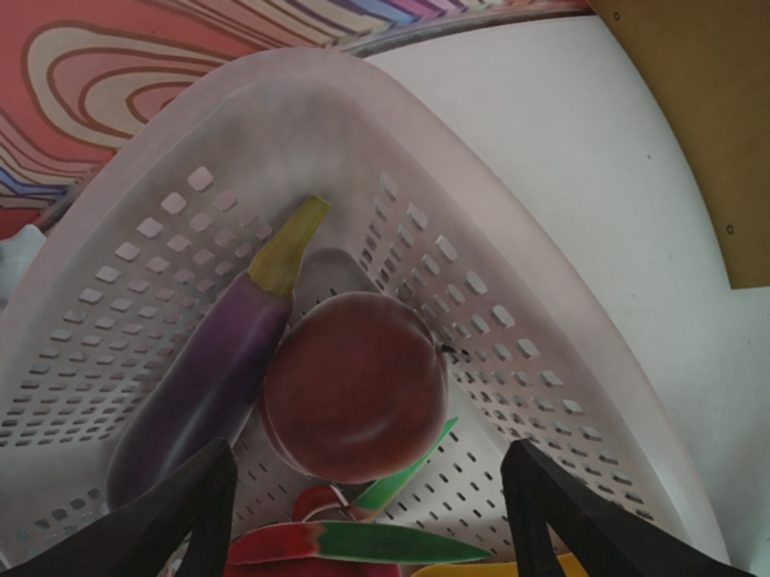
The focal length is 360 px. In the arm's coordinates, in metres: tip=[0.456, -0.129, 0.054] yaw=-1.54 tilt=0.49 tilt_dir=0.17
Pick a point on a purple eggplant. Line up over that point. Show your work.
Purple eggplant: at (253, 312)
Spot straight below the gripper: (373, 450)
Error right in the image ≈ -0.041 m
Error up in the image ≈ 0.043 m
Image right, in the arm's axes = (cos(yaw), sin(yaw)) = (cos(-1.54), sin(-1.54)) = (0.031, -1.000)
Image up, in the arm's axes = (-sin(yaw), cos(yaw)) = (1.000, 0.031)
Move = error right × image right + error up × image up = -0.041 × (0.031, -1.000) + 0.043 × (1.000, 0.031) = (0.042, 0.042) m
Target = tip + move = (0.456, -0.129) + (0.042, 0.042) = (0.498, -0.087) m
Distance to move = √(0.042² + 0.042²) = 0.059 m
Lined up before moving (within 0.02 m)? 0.059 ≥ 0.02, so no
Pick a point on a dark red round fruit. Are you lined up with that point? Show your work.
Dark red round fruit: at (380, 366)
Spot straight below the gripper: (373, 450)
Error right in the image ≈ 0.002 m
Error up in the image ≈ 0.027 m
Image right, in the arm's axes = (cos(yaw), sin(yaw)) = (cos(-1.54), sin(-1.54)) = (0.031, -1.000)
Image up, in the arm's axes = (-sin(yaw), cos(yaw)) = (1.000, 0.031)
Move = error right × image right + error up × image up = 0.002 × (0.031, -1.000) + 0.027 × (1.000, 0.031) = (0.027, -0.001) m
Target = tip + move = (0.456, -0.129) + (0.027, -0.001) = (0.483, -0.130) m
Distance to move = √(0.027² + (-0.001)²) = 0.027 m
Lined up (within 0.02 m)? 0.027 ≥ 0.02, so no
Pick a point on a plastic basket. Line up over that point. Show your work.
Plastic basket: at (338, 119)
Spot straight below the gripper: (373, 450)
Error right in the image ≈ -0.007 m
Error up in the image ≈ 0.089 m
Image right, in the arm's axes = (cos(yaw), sin(yaw)) = (cos(-1.54), sin(-1.54)) = (0.031, -1.000)
Image up, in the arm's axes = (-sin(yaw), cos(yaw)) = (1.000, 0.031)
Move = error right × image right + error up × image up = -0.007 × (0.031, -1.000) + 0.089 × (1.000, 0.031) = (0.089, 0.010) m
Target = tip + move = (0.456, -0.129) + (0.089, 0.010) = (0.545, -0.119) m
Distance to move = √(0.089² + 0.010²) = 0.090 m
Lined up before moving (within 0.02 m)? 0.090 ≥ 0.02, so no
